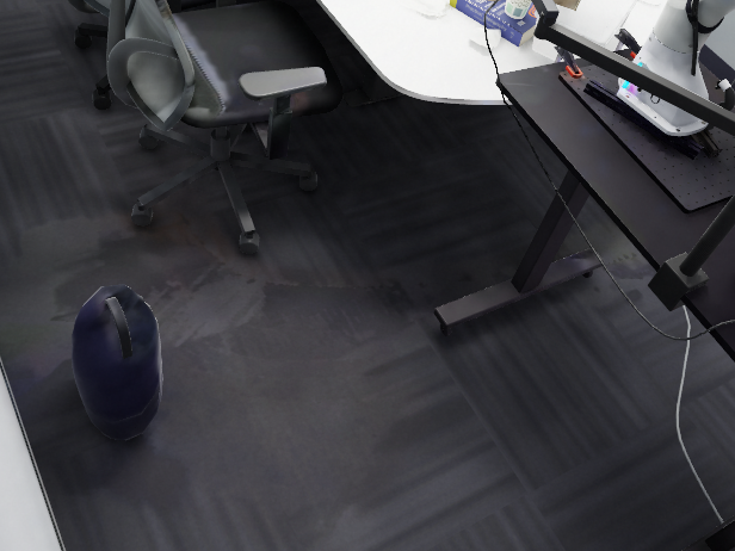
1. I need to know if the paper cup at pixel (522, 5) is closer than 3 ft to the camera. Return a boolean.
False
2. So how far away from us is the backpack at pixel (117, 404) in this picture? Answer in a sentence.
The distance between the lens and the backpack at pixel (117, 404) is 6.0 ft.
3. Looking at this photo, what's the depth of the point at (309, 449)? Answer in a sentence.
In camera coordinates, the point at (309, 449) has a depth of 6.8 ft.
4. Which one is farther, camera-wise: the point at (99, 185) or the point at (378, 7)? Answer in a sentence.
Depth comparison of the point at (99, 185) and the point at (378, 7): the farther is the point at (99, 185).
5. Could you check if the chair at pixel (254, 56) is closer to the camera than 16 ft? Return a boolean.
True
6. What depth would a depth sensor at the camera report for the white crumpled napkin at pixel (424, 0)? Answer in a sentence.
Seen from the camera, the white crumpled napkin at pixel (424, 0) lies at a depth of 6.9 ft.
